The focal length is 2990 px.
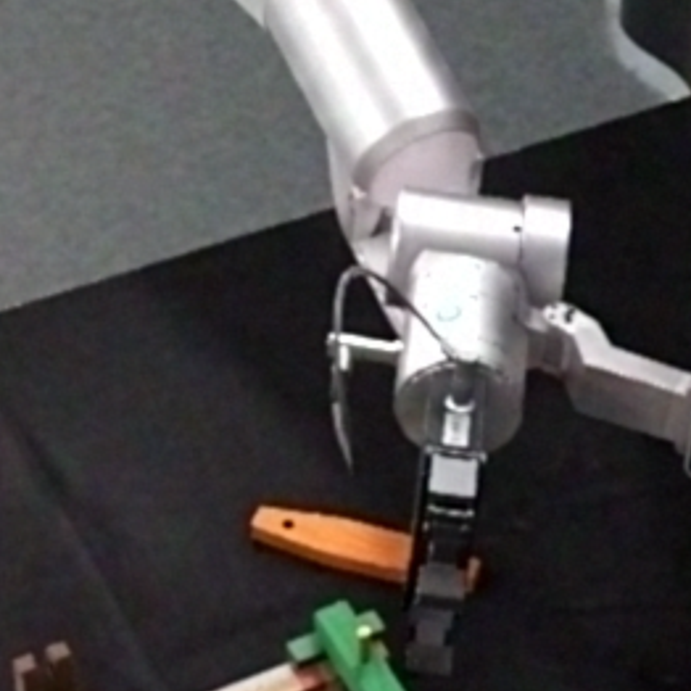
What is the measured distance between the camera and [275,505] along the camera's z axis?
1423mm

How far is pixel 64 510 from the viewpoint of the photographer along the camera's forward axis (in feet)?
4.663

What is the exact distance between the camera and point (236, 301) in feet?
4.998

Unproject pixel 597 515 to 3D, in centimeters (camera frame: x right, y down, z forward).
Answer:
(12.0, 8.1, 141.7)

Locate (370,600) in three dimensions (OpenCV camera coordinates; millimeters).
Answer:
(12, 117, 1380)

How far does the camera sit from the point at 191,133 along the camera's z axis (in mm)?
2762

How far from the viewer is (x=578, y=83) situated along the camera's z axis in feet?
9.226

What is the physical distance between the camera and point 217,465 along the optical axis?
1442mm

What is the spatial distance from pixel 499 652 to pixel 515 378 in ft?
0.433

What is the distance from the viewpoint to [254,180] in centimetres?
271.4

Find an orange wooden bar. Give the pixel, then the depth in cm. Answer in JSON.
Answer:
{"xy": [378, 547], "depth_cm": 139.1}

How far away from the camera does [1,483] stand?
1.434 meters
